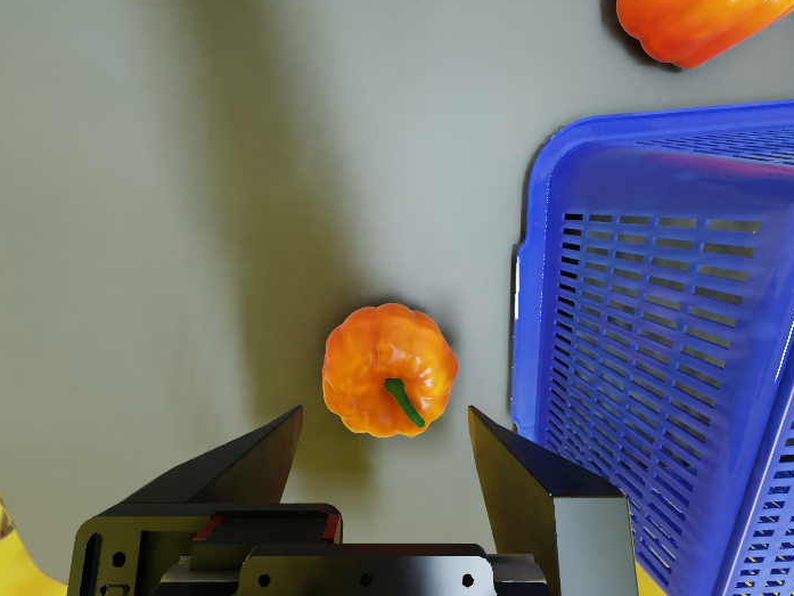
Prompt: What's the move from fingertips to the surface at (x=493, y=222), per gripper axis?
A: 2.5 inches right, 4.6 inches down, 0.3 inches forward B: 2.5 inches right, 4.6 inches up, 0.3 inches forward C: 2.5 inches left, 4.6 inches down, 0.3 inches forward D: 2.5 inches left, 4.6 inches up, 0.3 inches forward
Response: B: 2.5 inches right, 4.6 inches up, 0.3 inches forward

Prompt: Is the surface at (x=109, y=400) right of the gripper or left of it?
A: left B: right
Response: A: left

Prompt: How far ahead of your fingertips is the surface at (x=154, y=432), counting only the way the gripper faces?
A: 8.8 inches B: 2.6 inches C: 4.8 inches
Response: B: 2.6 inches

Prompt: How far apart sideways are the gripper tips and the surface at (x=154, y=432), and in what direction?
A: 6.8 inches right B: 6.8 inches left
Response: B: 6.8 inches left

Prompt: 4.2 inches forward along the gripper axis — would that still leave it short of the surface at (x=109, y=400)?
A: Yes B: No
Response: B: No

